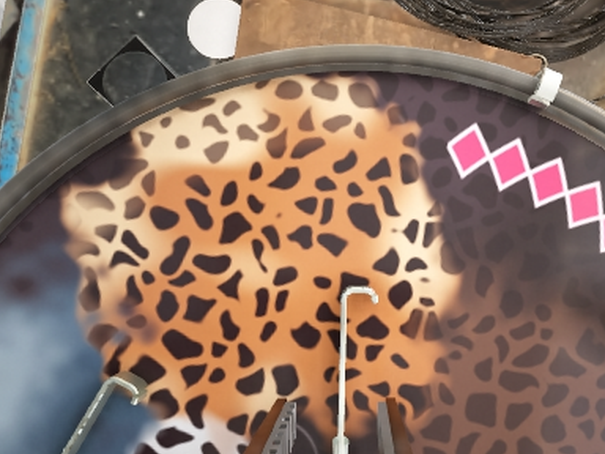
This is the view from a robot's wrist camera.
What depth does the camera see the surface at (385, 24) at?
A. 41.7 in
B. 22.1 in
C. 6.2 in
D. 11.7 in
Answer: B
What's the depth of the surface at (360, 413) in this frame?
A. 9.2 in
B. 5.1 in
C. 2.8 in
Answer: B
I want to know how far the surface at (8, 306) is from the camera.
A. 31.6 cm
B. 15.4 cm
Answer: B
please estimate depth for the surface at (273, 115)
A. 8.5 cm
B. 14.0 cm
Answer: B
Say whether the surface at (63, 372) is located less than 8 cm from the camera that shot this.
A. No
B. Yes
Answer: A
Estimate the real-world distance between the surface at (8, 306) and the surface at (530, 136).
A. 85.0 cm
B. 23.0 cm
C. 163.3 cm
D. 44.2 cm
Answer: B
